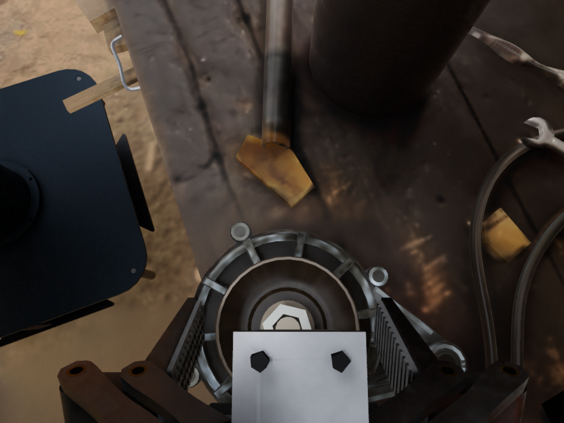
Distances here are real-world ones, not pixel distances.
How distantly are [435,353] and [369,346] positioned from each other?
0.04 meters

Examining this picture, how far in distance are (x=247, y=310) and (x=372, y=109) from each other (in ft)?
0.66

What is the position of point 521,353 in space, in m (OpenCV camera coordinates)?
(0.172, 0.102, 0.292)

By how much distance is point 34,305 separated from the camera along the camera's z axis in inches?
31.54

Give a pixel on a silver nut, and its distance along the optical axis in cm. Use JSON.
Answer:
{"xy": [270, 319], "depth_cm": 19.5}

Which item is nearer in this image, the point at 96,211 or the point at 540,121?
the point at 540,121

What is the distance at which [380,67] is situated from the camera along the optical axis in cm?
27.7

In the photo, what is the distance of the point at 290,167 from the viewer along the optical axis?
0.33m

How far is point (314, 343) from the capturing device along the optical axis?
0.271 feet

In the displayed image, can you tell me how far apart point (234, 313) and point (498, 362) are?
0.12 m

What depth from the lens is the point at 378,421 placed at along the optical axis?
0.366ft

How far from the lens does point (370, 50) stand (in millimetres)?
264

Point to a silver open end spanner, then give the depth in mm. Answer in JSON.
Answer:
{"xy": [538, 123], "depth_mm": 333}

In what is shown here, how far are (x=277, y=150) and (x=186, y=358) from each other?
205 millimetres

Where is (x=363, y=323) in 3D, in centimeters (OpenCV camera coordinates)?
(5.1, 6.9, 25.3)

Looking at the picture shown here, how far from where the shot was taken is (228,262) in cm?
25.6

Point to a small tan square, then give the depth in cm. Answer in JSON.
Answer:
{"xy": [508, 236], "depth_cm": 31.8}

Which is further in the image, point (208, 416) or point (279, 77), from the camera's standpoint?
point (279, 77)

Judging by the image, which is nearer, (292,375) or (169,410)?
(292,375)

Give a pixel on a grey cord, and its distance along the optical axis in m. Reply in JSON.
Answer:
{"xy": [524, 284], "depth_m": 0.307}

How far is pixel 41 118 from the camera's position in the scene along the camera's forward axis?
0.89 meters
